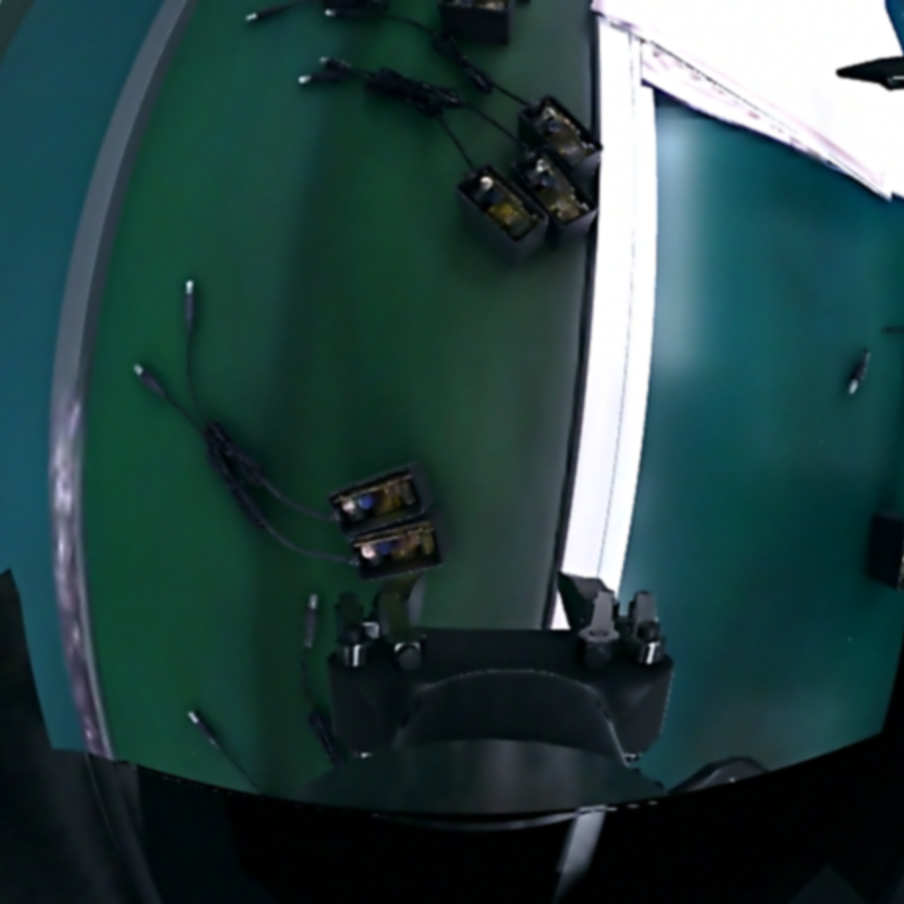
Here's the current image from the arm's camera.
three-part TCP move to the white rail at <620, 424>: Right by 7.4 cm, then up by 7.5 cm, then forward by 4.3 cm.
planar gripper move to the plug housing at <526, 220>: Right by 2.1 cm, then up by 18.8 cm.
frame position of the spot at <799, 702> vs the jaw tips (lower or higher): Lower.
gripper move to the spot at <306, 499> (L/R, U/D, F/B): Left by 11.6 cm, then up by 2.7 cm, then forward by 6.8 cm.
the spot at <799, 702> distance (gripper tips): 28.7 cm.
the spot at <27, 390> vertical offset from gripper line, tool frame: Up by 11.2 cm.
